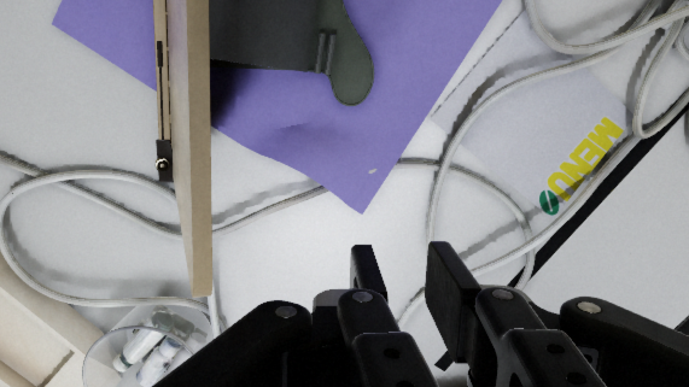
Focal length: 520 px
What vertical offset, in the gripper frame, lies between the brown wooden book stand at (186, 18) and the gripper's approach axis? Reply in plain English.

Nudge it 82 millimetres up.

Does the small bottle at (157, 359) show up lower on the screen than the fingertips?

Yes.

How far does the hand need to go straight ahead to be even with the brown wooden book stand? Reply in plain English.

79 millimetres.

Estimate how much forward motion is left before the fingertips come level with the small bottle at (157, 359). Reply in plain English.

About 299 millimetres along the axis.

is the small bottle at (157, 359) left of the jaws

yes

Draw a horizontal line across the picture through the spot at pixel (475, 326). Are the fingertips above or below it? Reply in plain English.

In the picture, the fingertips are above the spot at pixel (475, 326).

